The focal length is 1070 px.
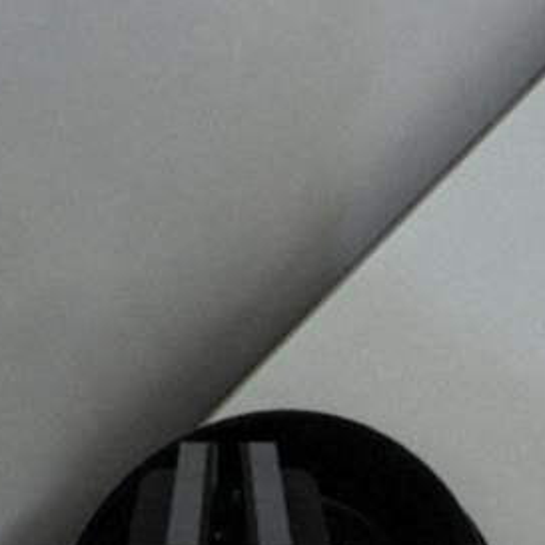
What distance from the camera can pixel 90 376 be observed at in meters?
0.260

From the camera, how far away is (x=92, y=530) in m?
0.216

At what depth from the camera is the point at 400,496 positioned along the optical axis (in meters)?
0.224

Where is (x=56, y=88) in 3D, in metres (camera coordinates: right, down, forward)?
(-0.043, -0.036, 0.208)

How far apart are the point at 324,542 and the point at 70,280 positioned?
9.0 cm

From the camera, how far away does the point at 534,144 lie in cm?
34.7

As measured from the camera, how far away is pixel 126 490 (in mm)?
220

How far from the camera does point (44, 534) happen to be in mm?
277

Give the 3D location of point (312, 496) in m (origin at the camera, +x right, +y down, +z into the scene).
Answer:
(0.007, 0.040, 0.193)

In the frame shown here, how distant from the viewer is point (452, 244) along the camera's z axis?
0.328 m

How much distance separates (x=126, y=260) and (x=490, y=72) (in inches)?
5.96

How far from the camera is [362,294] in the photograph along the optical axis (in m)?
0.323

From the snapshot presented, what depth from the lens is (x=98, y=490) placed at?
28.6cm

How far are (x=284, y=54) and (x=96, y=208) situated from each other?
0.062 metres

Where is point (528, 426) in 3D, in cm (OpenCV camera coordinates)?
(6.7, 4.0, 28.7)
